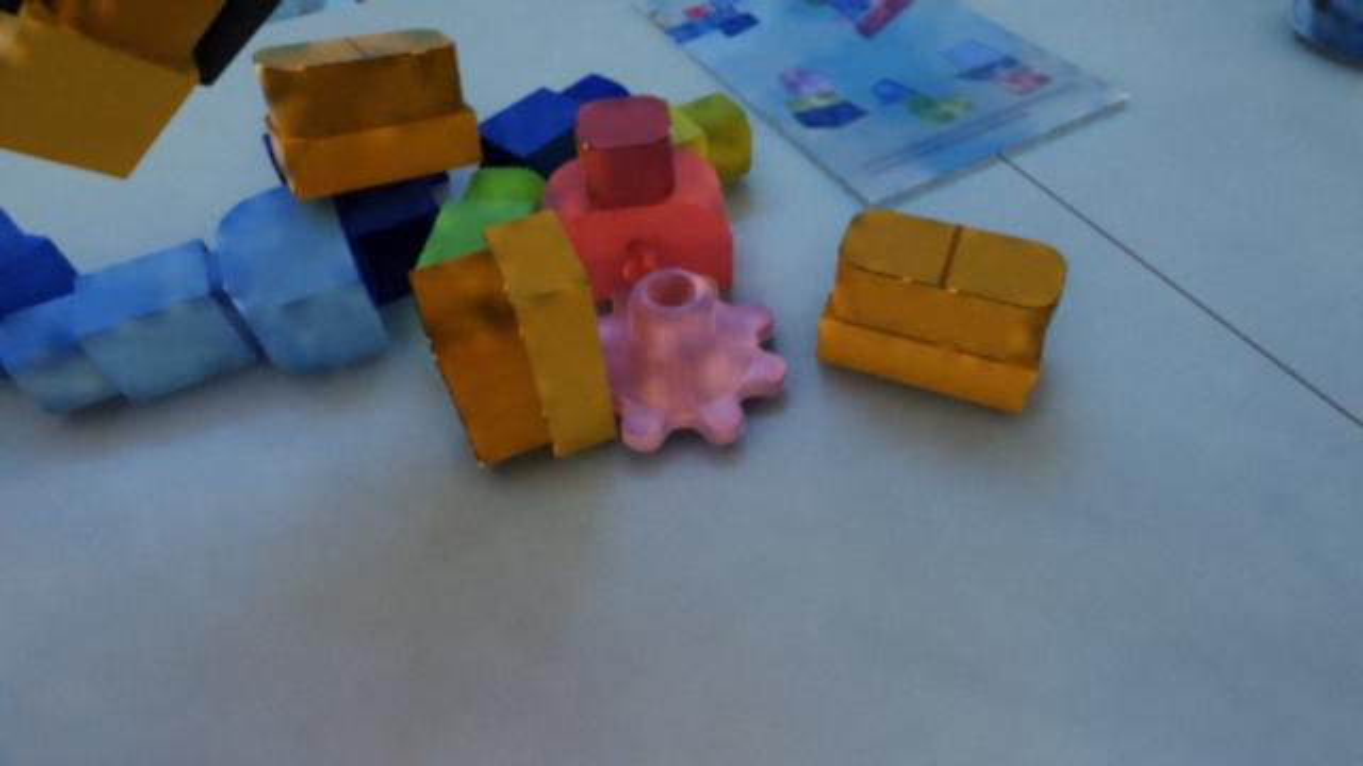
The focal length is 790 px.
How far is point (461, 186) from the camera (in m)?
0.319
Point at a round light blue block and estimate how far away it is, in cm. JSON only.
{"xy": [273, 245], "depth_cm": 25.0}
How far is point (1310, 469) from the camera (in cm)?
21.6
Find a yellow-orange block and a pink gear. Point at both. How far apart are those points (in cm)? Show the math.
Yellow-orange block: pixel (386, 98), depth ≈ 25.2 cm
Pink gear: pixel (671, 367), depth ≈ 22.9 cm
Offset in the image plane ≈ 12.5 cm
Depth offset = 25.2 − 22.9 = 2.3 cm
Distance = √(offset in the image plane² + depth offset²) = √(12.5² + 2.3²) = 12.7 cm
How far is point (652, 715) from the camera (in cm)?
18.2
